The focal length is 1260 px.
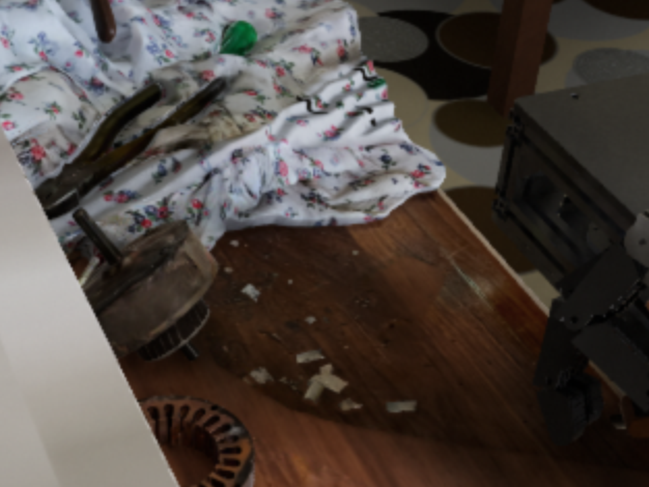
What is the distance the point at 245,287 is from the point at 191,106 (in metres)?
0.173

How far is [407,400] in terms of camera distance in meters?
0.761

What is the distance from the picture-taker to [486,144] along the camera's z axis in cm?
186.1

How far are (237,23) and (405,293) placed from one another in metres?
0.317

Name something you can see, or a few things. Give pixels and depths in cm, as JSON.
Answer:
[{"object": "pliers", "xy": [50, 199], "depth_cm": 85.6}]

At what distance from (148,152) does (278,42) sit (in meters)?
0.183

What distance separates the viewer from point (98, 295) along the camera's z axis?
73.2cm

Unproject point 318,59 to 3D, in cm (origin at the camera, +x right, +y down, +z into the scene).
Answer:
(-0.5, -14.7, 101.5)

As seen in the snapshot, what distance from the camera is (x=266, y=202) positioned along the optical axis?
88.4cm

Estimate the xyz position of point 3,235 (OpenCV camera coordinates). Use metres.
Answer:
(-0.132, -0.003, 0.520)

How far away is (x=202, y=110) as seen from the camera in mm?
947

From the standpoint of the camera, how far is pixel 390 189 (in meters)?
0.924

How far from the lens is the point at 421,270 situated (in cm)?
86.4

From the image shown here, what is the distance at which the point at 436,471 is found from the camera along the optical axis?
2.351 feet
